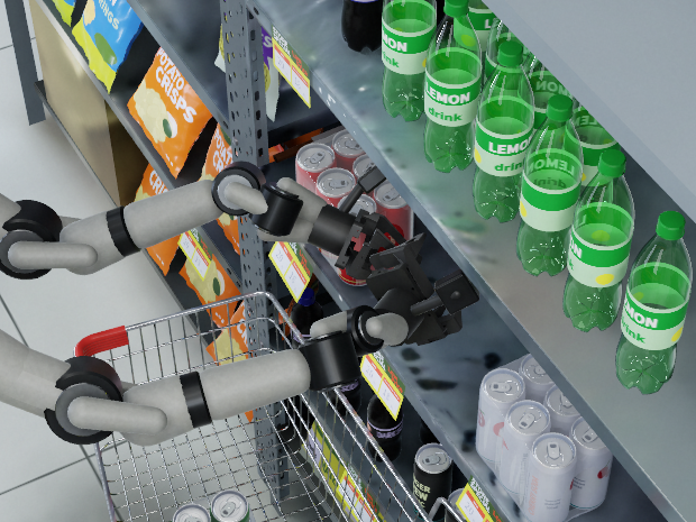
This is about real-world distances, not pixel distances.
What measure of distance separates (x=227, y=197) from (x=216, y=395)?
31.7cm

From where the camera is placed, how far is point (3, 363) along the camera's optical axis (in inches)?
75.07

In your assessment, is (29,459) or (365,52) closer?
(365,52)

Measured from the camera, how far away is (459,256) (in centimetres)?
198.5

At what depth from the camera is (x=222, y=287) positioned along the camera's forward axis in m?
3.344

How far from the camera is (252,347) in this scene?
2984 millimetres

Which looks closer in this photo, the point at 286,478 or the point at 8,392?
the point at 8,392

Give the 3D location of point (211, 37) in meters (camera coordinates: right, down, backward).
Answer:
(-0.218, -0.357, -2.754)

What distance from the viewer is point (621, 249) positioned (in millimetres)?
1786

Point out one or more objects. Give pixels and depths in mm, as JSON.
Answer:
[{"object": "green bottle", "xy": [496, 143], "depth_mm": 1901}]

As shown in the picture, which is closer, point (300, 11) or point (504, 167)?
point (504, 167)

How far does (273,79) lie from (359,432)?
0.585m

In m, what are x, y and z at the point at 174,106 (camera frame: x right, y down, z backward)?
(-0.308, -0.276, -3.067)

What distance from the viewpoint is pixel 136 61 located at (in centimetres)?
330.3

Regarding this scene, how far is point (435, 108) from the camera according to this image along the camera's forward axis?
1.983 m

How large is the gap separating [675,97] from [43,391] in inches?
31.12

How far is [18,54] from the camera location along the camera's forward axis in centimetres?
379.7

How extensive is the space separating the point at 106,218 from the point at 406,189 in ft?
1.361
